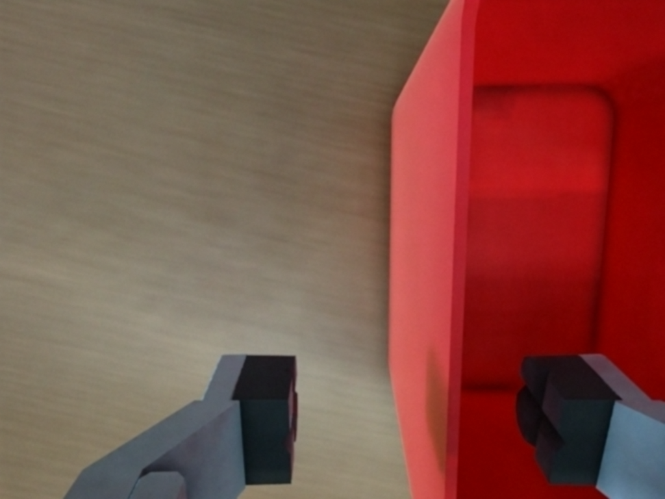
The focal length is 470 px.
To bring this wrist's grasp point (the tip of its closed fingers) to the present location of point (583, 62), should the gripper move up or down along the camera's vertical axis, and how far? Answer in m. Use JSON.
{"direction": "up", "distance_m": 0.086}

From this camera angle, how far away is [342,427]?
8.07 inches

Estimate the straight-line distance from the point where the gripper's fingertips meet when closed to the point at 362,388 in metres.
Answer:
0.109

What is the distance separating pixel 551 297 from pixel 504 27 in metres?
0.117

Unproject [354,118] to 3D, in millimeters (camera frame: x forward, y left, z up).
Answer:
(184, -9, 51)

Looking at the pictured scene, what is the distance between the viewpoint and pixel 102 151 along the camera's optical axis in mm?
186

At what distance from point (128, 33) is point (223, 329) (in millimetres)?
121

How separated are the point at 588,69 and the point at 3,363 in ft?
0.831

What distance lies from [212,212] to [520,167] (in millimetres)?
123

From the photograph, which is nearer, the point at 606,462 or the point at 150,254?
the point at 606,462

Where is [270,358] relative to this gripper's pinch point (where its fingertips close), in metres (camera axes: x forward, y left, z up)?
(-0.008, 0.027, 0.007)

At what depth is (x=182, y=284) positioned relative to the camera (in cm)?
19.5

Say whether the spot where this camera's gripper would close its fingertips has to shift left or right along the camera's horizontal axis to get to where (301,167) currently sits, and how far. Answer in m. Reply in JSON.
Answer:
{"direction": "left", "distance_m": 0.028}

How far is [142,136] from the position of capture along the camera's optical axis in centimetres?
18.5

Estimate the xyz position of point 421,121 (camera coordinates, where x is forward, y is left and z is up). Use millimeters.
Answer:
(104, -20, 28)

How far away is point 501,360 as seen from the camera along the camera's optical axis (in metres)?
0.197

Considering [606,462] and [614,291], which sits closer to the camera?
[606,462]

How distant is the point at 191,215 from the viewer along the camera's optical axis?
19.0 centimetres

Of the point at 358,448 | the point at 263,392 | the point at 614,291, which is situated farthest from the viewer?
the point at 358,448

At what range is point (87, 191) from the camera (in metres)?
0.189

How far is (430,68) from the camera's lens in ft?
0.300

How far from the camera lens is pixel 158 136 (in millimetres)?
185

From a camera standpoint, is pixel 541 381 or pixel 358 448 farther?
pixel 358 448

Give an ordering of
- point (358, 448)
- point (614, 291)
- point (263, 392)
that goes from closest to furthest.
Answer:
point (263, 392) < point (614, 291) < point (358, 448)

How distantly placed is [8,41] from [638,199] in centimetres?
24.1

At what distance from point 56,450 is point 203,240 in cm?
11.6

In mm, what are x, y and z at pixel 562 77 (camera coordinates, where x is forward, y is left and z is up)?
(166, -81, 61)
